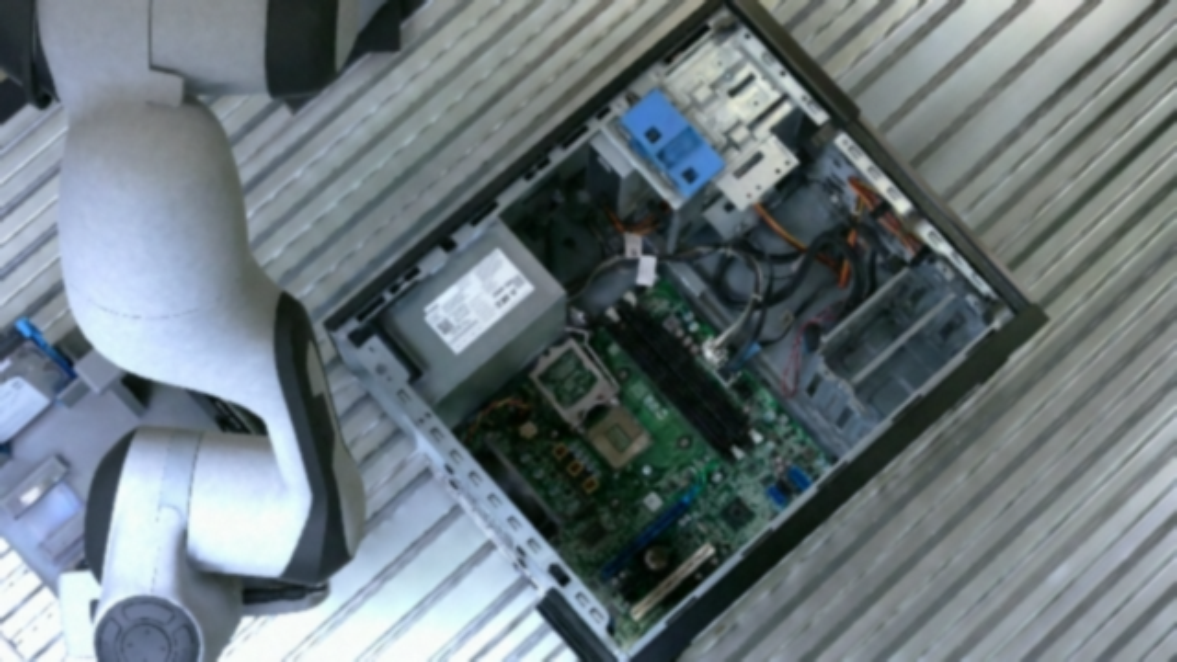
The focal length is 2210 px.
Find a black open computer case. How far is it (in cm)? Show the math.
Pixel: (609, 455)
Edge pixels: (471, 516), (892, 147)
Size in pixels = √((892 - 471)² + (516 - 147)²) = 560 px
Actual size ≈ 42.8 cm
Distance from the camera = focal length · actual size / size in pixels = 2210 · 42.8 / 560 = 168.9 cm
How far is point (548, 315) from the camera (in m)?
1.71
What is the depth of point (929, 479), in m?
1.83
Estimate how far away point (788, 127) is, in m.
1.76
